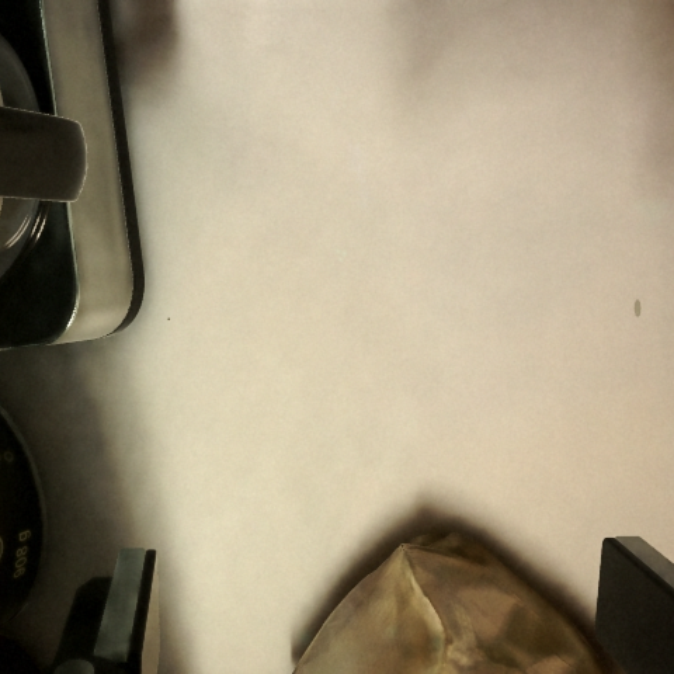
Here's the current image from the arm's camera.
> Looking at the image, how far left or right of the fingertips is the spot at [544, 4]?
A. left by 9 cm
B. right by 9 cm
B
> Relative to my fingertips, how far to the side is the spot at [587, 25]?
A. left by 10 cm
B. right by 10 cm
B
> Is the spot at [587, 25] beyond where the jaws end up after a 35 cm advance along their pointing direction?
A. No
B. Yes
A
> Advance the TCP 30 cm along its approach direction: would it remain short of the spot at [544, 4]?
A. No
B. Yes
A
